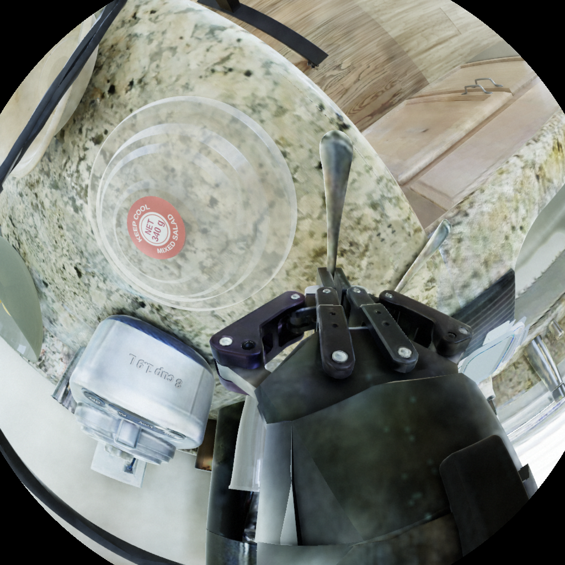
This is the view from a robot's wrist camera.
ok so the clear lid at x=155, y=185 and the flat blue-grey slab at x=482, y=360, which one is further away from the camera in this shot
Format: JSON
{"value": "flat blue-grey slab"}
Quick one: point x=360, y=354 nearer the lens than the cabinet door at x=410, y=136? Format: JSON
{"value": true}
Is point x=460, y=292 or point x=165, y=481 the nearer one? Format: JSON
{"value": "point x=460, y=292"}
How far is point x=376, y=354 located from the flat blue-grey slab at x=482, y=360 in metres? Format: JSON
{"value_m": 0.424}
